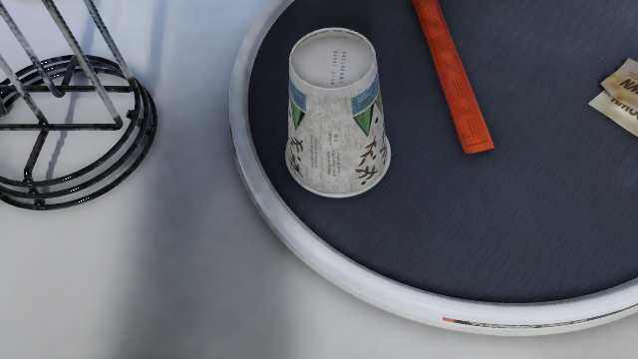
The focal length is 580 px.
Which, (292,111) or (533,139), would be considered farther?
(533,139)

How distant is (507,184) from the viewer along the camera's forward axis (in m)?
0.465

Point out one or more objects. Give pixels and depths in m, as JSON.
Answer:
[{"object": "red wrapped chopsticks", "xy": [472, 114], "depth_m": 0.498}, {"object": "wire holder", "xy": [103, 91], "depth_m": 0.455}, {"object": "sugar packet", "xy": [613, 113], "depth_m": 0.491}]

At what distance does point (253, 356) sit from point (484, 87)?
306 millimetres

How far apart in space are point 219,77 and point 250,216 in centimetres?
16.6

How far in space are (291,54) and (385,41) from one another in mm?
188

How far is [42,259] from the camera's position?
477 millimetres

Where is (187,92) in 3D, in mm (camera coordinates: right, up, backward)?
(-129, 86, -569)

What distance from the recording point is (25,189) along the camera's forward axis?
1.695ft

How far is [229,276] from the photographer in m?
0.457

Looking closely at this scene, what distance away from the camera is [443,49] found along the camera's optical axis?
0.543 meters

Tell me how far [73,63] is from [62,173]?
10.7 cm

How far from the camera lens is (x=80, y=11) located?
0.646 meters

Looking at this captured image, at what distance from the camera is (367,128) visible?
420 millimetres

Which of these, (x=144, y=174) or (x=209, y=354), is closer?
(x=209, y=354)

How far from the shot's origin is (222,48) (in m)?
0.599

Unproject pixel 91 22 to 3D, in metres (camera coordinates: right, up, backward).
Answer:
(-0.249, 0.172, -0.635)

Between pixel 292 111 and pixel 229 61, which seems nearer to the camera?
pixel 292 111
